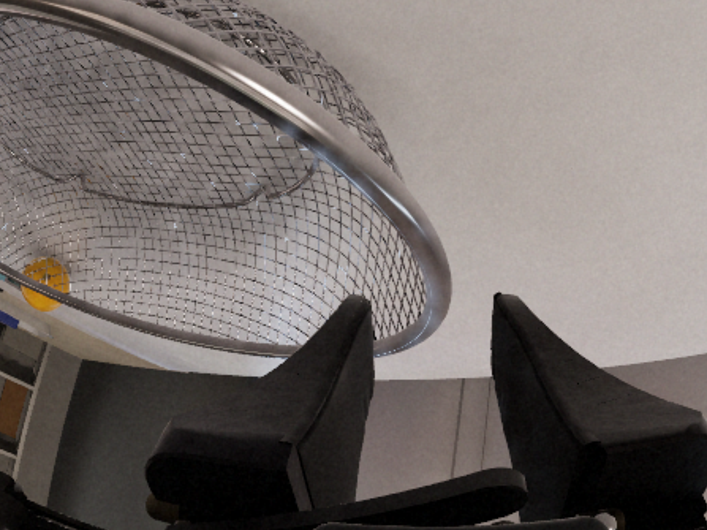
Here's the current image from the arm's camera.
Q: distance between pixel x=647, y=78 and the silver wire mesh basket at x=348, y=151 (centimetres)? 10.4
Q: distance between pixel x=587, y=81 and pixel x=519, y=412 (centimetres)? 10.0
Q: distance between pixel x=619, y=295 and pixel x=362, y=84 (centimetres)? 20.0
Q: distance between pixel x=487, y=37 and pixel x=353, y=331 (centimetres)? 8.9
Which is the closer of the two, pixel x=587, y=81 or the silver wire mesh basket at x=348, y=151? silver wire mesh basket at x=348, y=151
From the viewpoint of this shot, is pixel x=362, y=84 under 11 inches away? yes
